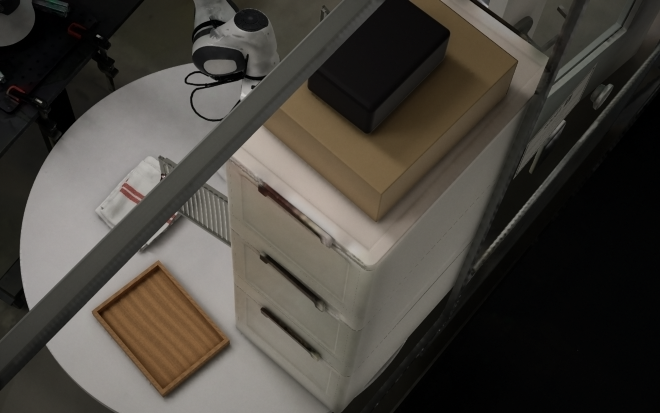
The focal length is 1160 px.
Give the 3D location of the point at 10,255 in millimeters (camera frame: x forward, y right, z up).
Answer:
(3329, -914, -141)

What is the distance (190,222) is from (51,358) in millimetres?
857

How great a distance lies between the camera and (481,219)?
2230mm

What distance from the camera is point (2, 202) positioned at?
3397 millimetres

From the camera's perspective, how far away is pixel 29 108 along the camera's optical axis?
2579 millimetres

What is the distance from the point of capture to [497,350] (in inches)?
129.34

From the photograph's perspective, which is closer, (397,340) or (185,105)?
(397,340)

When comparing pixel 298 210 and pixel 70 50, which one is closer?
pixel 298 210

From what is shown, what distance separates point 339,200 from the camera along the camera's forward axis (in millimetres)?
1732

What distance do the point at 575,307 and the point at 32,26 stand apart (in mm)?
1709

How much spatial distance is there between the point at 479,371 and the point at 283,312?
4.047ft

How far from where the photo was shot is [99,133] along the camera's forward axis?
267.6cm

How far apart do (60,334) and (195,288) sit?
0.983 feet

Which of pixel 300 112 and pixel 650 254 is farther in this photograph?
pixel 650 254

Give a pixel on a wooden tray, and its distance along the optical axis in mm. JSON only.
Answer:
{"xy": [201, 362], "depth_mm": 2436}

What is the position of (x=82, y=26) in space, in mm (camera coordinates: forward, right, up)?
(2647, -563, 408)

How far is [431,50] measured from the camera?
1.65 metres

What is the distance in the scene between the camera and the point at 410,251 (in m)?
1.84
